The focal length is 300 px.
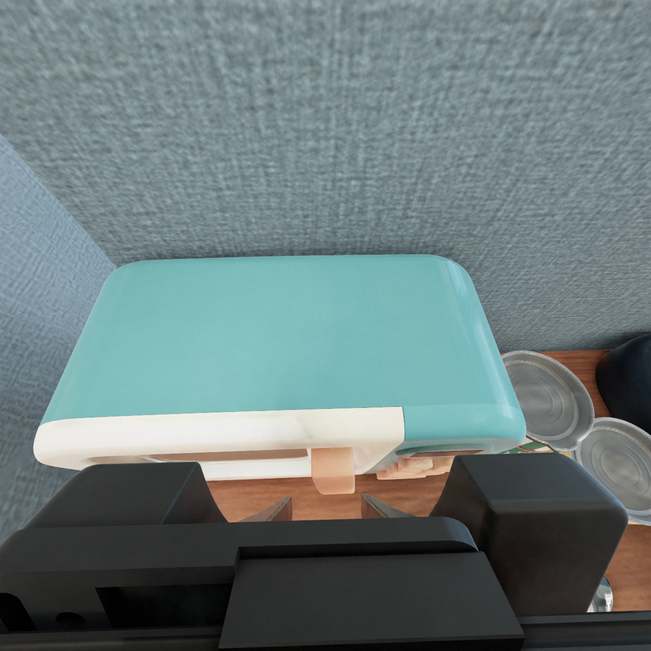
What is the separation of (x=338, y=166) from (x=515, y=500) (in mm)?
139

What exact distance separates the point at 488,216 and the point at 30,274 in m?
0.321

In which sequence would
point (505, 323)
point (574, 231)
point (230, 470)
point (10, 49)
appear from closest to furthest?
1. point (10, 49)
2. point (574, 231)
3. point (230, 470)
4. point (505, 323)

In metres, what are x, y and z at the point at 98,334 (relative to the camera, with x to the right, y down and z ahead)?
(-0.104, 0.004, 0.137)

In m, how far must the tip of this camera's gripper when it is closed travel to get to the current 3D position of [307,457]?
0.074

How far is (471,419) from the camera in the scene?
118mm

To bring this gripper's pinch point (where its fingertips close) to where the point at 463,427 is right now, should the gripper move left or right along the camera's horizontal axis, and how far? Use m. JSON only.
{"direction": "right", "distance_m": 0.054}

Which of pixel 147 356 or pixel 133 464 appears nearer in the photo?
pixel 133 464

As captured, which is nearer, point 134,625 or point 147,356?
point 134,625

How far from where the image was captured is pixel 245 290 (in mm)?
148

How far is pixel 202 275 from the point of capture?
0.503 feet

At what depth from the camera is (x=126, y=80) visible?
0.108 metres

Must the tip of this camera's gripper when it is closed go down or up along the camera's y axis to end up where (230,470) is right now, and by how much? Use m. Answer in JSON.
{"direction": "down", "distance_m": 0.025}

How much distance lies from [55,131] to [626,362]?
16.45 inches

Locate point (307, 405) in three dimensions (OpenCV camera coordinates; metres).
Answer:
(-0.007, 0.032, 0.119)

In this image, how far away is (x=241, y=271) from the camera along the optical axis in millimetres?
155

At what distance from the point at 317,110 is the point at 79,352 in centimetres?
14.8

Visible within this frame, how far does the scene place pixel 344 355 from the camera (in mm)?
131

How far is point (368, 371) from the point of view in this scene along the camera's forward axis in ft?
0.416

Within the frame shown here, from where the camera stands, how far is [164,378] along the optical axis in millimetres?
124

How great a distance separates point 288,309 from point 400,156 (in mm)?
87

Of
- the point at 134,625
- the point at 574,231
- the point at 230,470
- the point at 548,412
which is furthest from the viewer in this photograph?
the point at 230,470

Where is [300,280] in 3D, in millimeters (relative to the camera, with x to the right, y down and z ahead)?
(-13, -23, 152)

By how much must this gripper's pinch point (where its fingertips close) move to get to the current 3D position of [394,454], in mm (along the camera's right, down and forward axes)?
(35, -20, 8)

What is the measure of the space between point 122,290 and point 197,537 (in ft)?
0.490

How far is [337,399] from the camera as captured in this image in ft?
0.394

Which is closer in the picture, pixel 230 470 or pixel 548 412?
pixel 548 412
